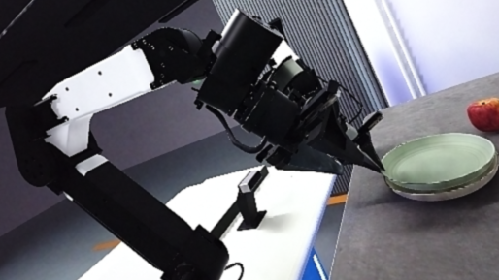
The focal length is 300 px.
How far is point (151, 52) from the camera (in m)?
0.332
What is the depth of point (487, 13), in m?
1.471
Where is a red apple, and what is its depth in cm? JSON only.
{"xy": [494, 115], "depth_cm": 62.3}
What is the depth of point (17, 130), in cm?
39.3
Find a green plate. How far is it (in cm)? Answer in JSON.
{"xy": [460, 149], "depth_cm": 59.1}
